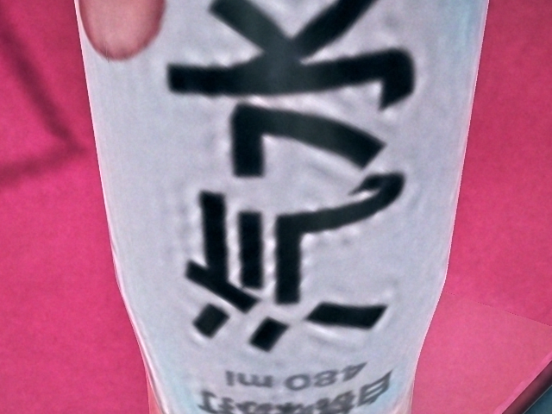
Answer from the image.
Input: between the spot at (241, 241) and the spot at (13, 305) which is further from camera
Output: The spot at (13, 305)
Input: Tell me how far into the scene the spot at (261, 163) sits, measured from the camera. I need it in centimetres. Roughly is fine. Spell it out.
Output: Seven centimetres
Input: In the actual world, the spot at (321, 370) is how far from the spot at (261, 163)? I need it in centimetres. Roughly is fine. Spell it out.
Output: Four centimetres
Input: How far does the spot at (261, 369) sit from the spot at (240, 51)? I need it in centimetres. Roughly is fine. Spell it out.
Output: Five centimetres
